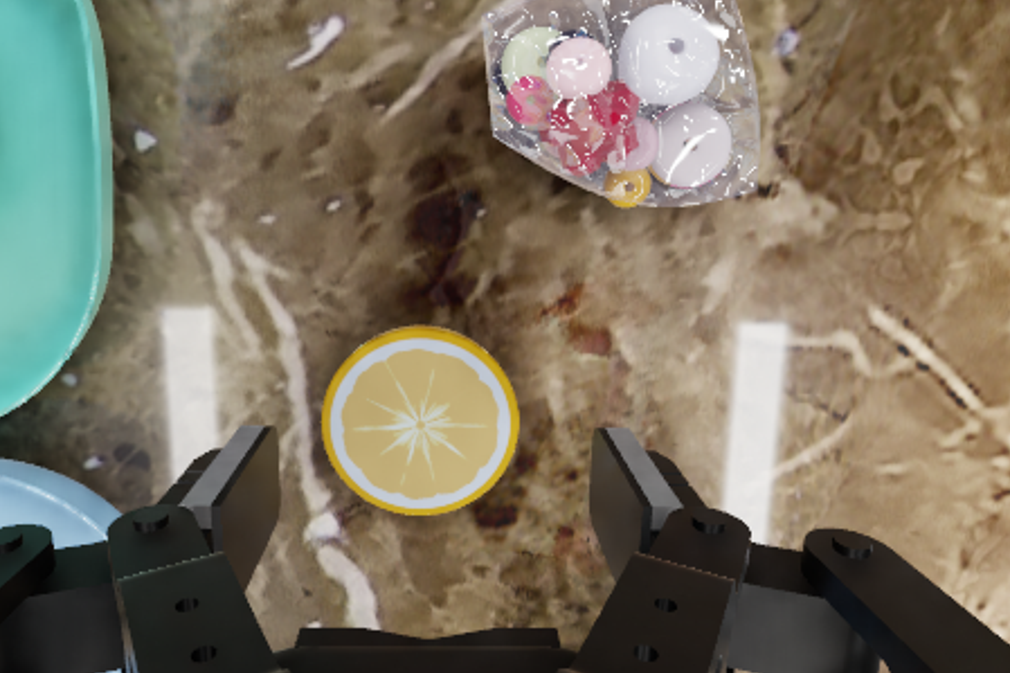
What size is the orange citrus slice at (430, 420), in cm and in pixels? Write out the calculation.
Actual size ≈ 5.0 cm
Opposite edges: (321, 420), (519, 420)
Apparent size = 519 - 321 = 198 px
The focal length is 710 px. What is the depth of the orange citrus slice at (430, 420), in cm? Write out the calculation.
Depth = focal length × actual size / apparent size = 710 × 5.0 / 198 = 17.9 cm
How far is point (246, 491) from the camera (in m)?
0.126
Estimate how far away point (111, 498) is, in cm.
19.0
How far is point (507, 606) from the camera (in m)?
0.199
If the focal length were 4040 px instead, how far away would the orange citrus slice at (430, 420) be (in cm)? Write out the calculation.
Depth = focal length × actual size / apparent size = 4040 × 5.0 / 198 = 102.0 cm
